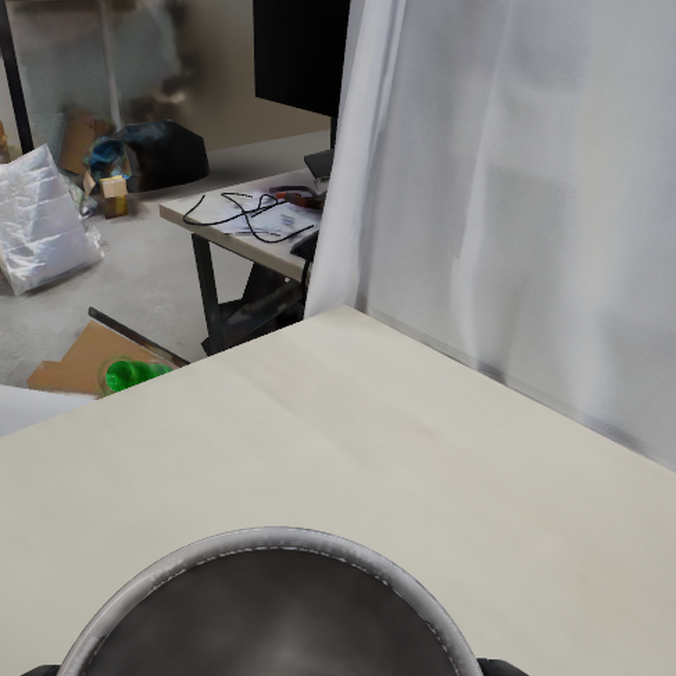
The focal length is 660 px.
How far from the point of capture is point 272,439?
0.59 meters

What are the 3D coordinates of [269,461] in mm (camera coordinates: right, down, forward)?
(-59, 108, 565)

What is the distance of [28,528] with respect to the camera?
489 mm

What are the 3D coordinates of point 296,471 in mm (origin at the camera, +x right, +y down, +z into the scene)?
(-36, 114, 555)

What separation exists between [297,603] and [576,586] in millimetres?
385

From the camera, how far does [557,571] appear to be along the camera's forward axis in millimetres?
472

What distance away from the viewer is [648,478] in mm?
561

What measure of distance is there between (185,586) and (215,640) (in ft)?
0.08

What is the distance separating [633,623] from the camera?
0.44 meters

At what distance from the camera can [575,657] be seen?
0.41 m

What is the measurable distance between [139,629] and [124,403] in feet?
1.79

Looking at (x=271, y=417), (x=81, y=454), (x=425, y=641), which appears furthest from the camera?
(x=271, y=417)

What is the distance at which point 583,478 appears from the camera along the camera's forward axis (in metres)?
0.56

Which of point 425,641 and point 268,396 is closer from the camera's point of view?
point 425,641

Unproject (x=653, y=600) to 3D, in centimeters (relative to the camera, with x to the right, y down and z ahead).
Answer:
(21.1, 17.7, 45.3)

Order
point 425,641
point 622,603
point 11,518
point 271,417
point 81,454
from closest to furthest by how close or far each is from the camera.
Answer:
point 425,641
point 622,603
point 11,518
point 81,454
point 271,417

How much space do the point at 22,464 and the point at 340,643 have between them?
1.625 feet

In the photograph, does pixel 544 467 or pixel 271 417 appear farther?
pixel 271 417

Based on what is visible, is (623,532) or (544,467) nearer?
(623,532)

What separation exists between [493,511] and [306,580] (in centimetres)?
42.0

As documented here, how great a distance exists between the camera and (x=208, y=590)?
0.13 metres

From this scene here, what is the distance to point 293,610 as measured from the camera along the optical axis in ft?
0.45

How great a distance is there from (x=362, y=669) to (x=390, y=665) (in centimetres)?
1.1
